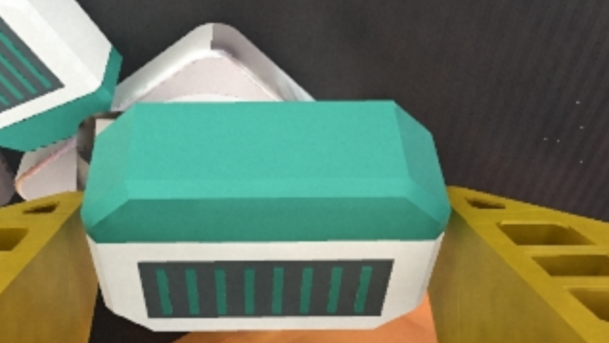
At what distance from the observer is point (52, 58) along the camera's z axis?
0.185m

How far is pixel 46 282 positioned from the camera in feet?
0.337

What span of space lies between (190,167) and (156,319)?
3.8 centimetres

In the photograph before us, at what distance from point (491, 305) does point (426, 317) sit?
8.00 inches

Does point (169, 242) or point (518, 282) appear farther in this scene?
point (169, 242)

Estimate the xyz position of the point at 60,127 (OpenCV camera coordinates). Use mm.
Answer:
(-71, -13, 204)

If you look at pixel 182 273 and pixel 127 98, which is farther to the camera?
pixel 127 98

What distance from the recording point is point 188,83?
0.203 metres

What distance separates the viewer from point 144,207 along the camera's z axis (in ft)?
0.359

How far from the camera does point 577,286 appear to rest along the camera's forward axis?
9.1 centimetres

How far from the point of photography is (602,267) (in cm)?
10.3

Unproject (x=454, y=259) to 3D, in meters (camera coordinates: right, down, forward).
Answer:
(0.024, 0.014, 0.120)

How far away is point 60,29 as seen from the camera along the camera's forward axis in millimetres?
183

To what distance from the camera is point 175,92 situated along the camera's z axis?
205 millimetres

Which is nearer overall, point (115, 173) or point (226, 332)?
point (115, 173)

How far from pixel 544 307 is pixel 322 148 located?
42mm

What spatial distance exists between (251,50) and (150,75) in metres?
0.031
